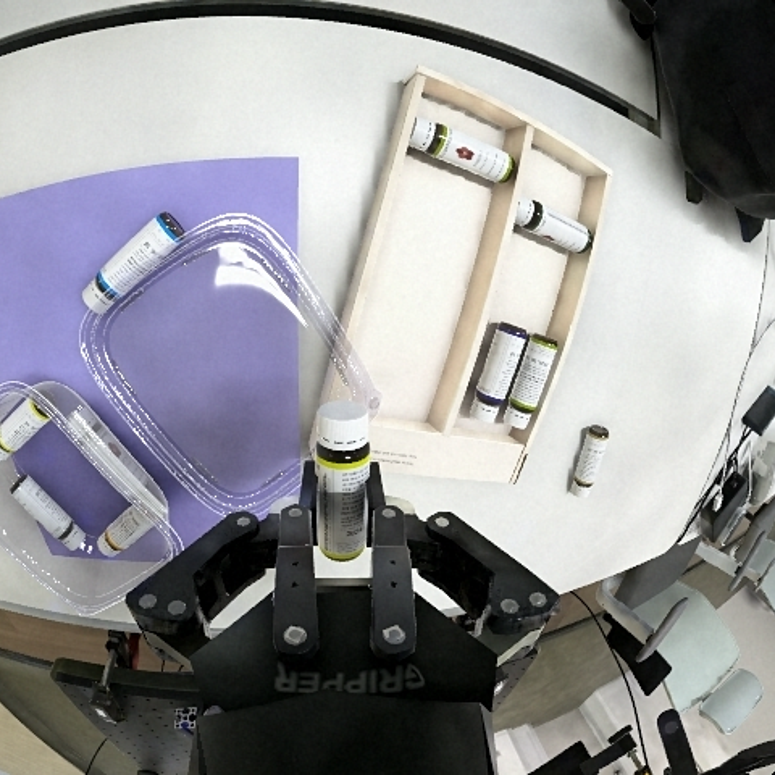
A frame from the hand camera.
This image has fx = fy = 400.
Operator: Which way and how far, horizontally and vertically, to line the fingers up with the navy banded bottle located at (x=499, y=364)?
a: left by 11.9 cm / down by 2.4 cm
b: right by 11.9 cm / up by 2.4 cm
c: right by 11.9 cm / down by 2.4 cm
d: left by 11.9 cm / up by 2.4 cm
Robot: b
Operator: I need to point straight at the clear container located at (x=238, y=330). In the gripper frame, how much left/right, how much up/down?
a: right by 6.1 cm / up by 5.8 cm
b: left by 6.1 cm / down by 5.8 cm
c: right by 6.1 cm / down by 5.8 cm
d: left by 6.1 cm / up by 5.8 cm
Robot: d
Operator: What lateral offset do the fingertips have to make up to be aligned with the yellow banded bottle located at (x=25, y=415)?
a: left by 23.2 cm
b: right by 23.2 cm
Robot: a
